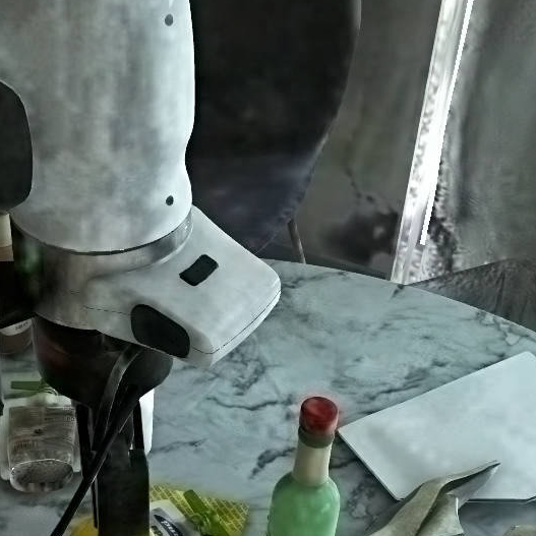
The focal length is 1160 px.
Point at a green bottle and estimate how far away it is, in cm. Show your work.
Pixel: (305, 515)
Edges: (270, 499), (338, 511)
Size in the image = √((338 − 270)² + (511 − 499)²) = 69 px
Physical size ≈ 4.8 cm
Depth = focal length × physical size / size in the image = 1160 × 4.8 / 69 = 80.7 cm
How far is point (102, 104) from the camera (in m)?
0.477
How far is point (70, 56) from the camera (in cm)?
46.6
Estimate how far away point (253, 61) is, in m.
1.994
